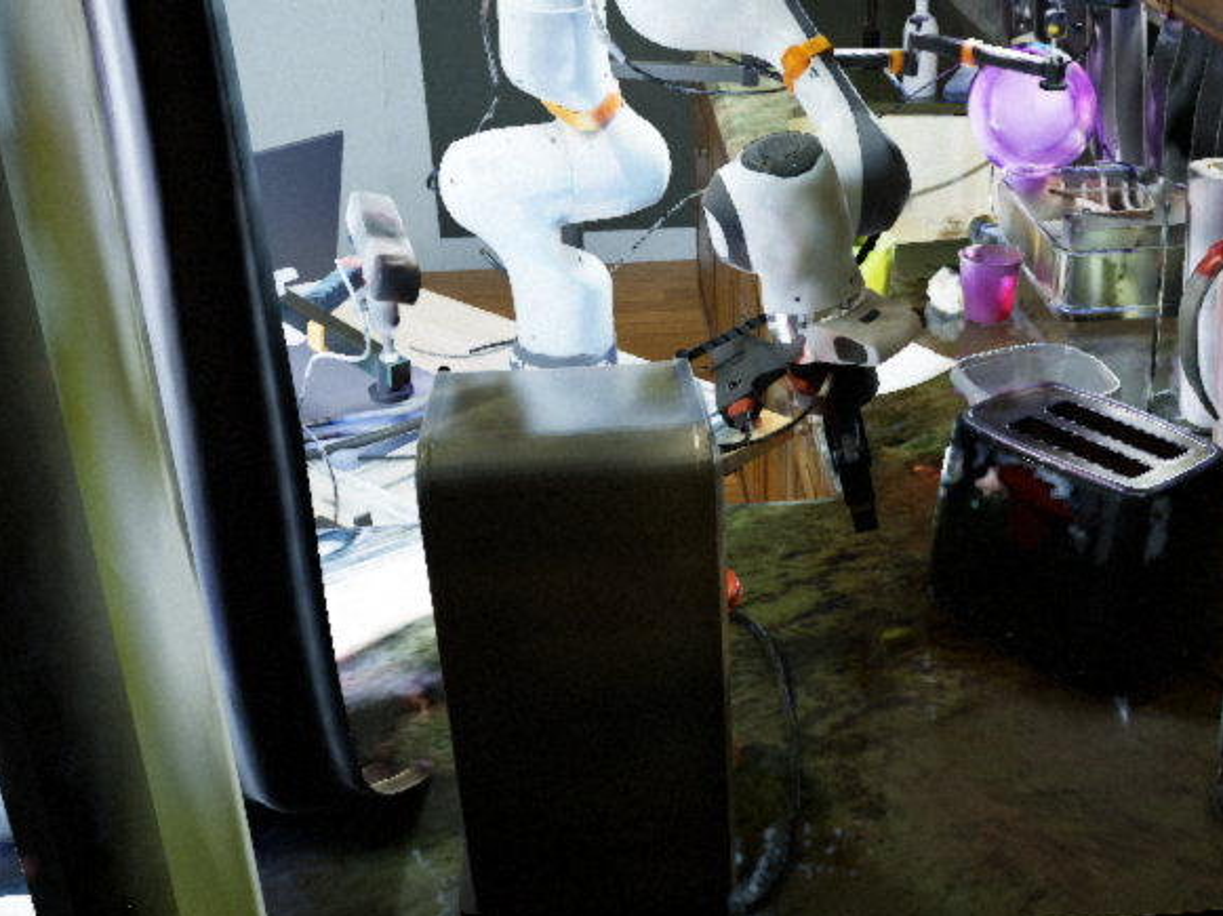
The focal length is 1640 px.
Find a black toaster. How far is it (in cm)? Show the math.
Position in the image: (1043, 474)
Endpoints: (1042, 669), (1130, 406)
Apparent size = sqrt((1130 - 1042)^2 + (669 - 406)^2) = 277 px
Physical size: about 24.5 cm
Distance = focal length * physical size / apparent size = 1640 * 24.5 / 277 = 145.1 cm
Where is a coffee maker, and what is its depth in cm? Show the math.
Position in the image: (527, 588)
Endpoints: (440, 658), (728, 638)
Apparent size = sqrt((728 - 440)^2 + (658 - 638)^2) = 289 px
Physical size: about 17.8 cm
Distance = focal length * physical size / apparent size = 1640 * 17.8 / 289 = 101.0 cm
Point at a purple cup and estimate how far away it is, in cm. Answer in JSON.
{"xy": [1000, 268], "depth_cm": 206.2}
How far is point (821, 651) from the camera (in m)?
1.44
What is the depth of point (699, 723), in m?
1.05
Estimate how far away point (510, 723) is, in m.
1.04
